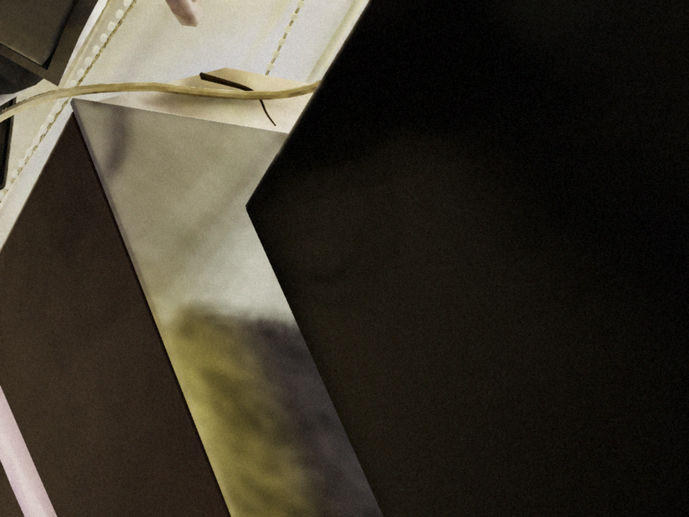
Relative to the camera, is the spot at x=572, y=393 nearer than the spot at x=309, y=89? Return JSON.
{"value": true}
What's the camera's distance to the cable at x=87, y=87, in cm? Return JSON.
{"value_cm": 69.3}
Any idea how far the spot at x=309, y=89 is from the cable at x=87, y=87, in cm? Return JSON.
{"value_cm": 9.8}
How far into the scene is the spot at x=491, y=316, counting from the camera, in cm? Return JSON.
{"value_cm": 52.9}
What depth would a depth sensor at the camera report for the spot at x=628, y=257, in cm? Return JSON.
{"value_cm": 48.6}
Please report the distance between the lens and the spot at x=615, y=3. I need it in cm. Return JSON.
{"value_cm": 50.3}
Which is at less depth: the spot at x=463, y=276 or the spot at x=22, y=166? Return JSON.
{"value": "spot at x=463, y=276"}
